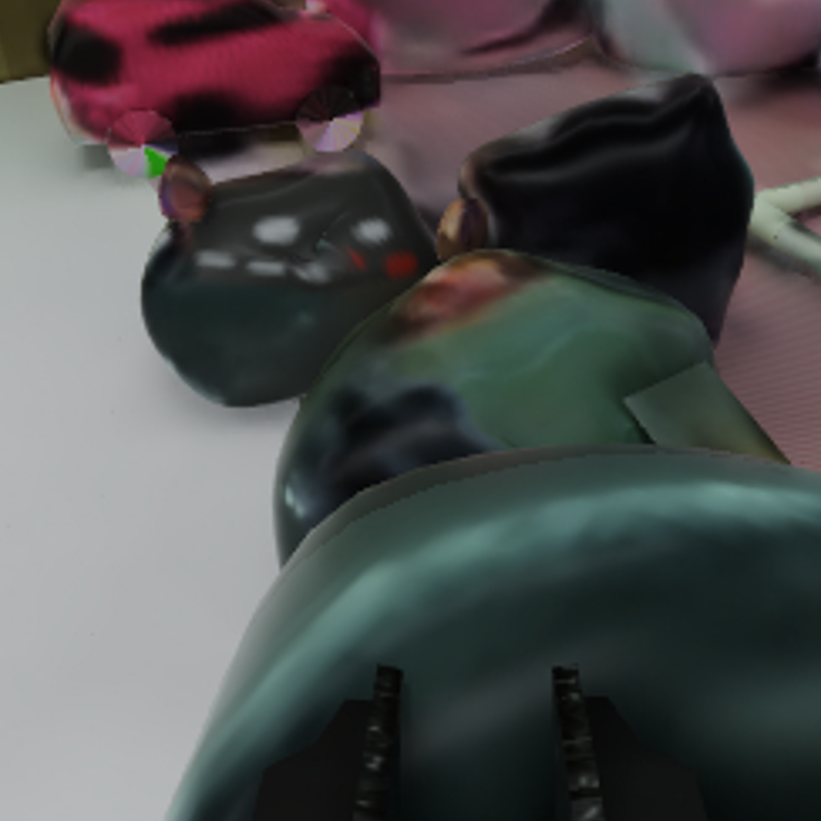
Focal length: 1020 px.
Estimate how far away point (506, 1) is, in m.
0.895
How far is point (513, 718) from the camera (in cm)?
12.7
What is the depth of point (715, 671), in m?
0.132
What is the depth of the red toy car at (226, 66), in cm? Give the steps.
Real size ≈ 23.8 cm
Edges: (50, 84), (372, 52)
Apparent size = √((372 - 50)² + (84 - 52)²) = 324 px
Depth = focal length × real size / apparent size = 1020 × 23.8 / 324 = 74.9 cm
